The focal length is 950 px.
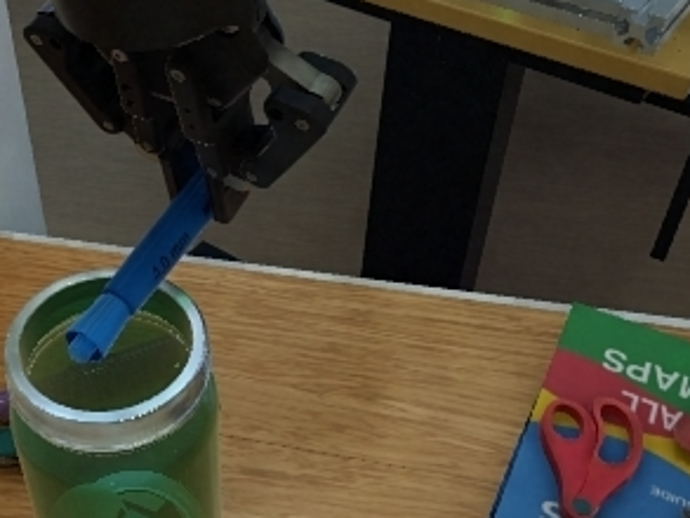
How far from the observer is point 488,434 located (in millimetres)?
585

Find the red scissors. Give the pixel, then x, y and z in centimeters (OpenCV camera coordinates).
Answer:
[599, 479], at (12.0, 10.8, 52.0)

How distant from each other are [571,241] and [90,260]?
127.0 cm

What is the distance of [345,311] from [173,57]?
0.339 metres

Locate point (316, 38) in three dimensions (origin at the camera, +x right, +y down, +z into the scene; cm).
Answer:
(-6.9, -51.0, 222.5)

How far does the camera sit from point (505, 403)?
601 mm

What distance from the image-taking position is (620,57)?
0.900 m

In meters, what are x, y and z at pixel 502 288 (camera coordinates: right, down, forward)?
(0.251, 0.046, 1.700)

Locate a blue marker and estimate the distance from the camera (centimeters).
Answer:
[194,213], 39.7 centimeters

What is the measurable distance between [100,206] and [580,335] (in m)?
1.320

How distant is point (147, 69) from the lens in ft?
1.125

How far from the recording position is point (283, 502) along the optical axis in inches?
21.18

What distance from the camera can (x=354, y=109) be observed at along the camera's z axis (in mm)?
2036

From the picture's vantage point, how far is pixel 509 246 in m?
1.775

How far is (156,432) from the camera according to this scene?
37.9 cm
